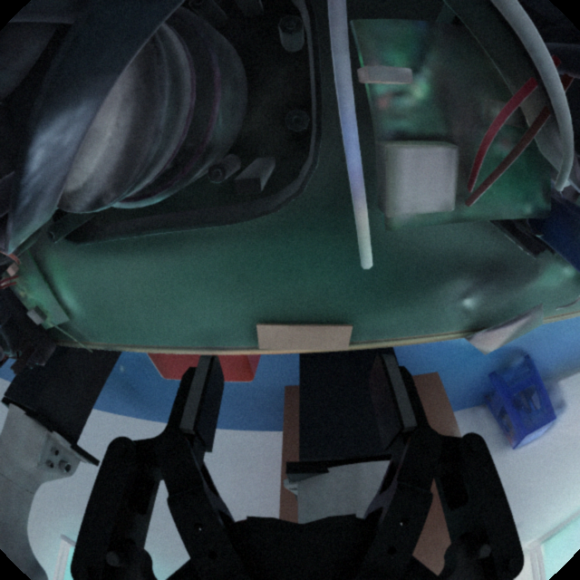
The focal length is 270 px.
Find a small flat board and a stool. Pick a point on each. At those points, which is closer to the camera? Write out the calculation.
Small flat board: at (296, 336), depth: about 13.0 cm
Stool: at (535, 426), depth: about 95.7 cm
Depths: 13.0 < 95.7
Answer: small flat board
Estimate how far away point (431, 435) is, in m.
0.07
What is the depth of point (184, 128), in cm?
5.0
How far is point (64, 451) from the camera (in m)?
0.34
